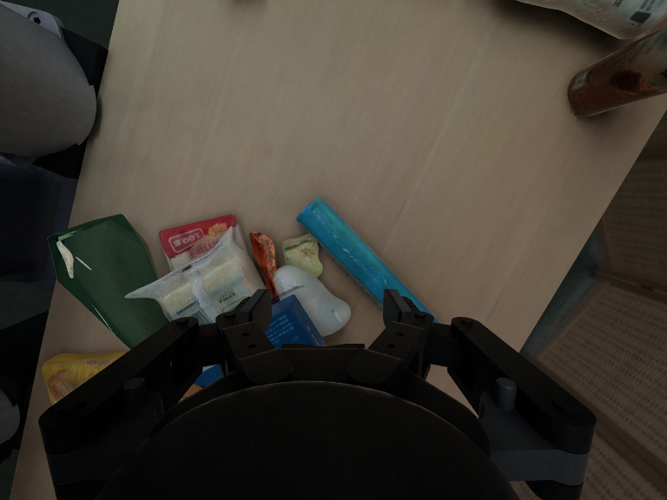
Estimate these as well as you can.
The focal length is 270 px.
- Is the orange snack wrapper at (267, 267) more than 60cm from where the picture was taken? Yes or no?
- no
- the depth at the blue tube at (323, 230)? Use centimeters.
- approximately 34.0cm
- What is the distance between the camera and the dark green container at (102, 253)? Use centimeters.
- approximately 31.1cm
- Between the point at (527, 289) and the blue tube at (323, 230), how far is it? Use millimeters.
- approximately 324mm
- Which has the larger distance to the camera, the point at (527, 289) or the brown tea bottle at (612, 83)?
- the point at (527, 289)
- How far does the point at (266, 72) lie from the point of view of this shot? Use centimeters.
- approximately 34.4cm
